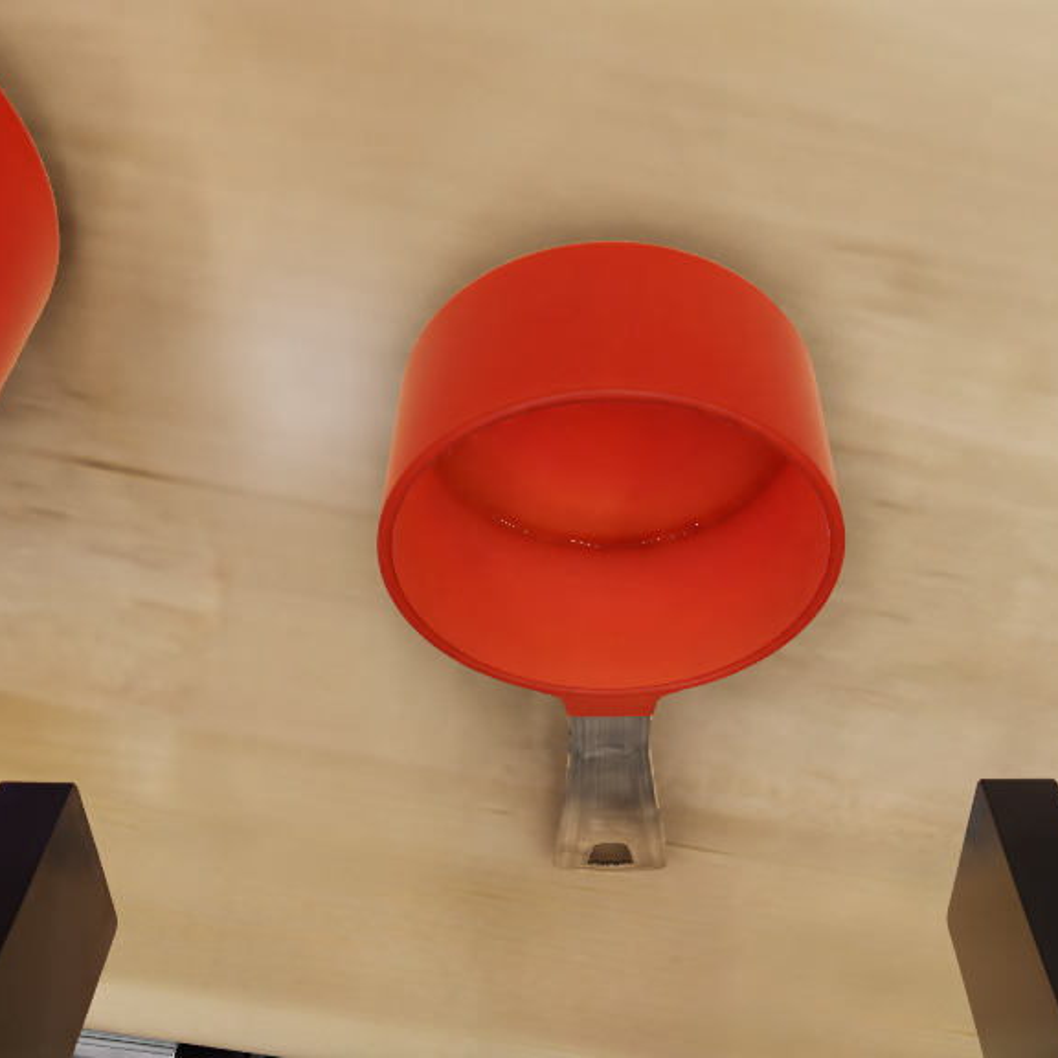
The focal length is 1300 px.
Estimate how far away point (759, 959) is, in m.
0.273
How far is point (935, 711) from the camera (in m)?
0.236
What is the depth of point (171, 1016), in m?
0.286
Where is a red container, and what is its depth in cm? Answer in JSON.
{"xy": [540, 533], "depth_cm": 21.3}
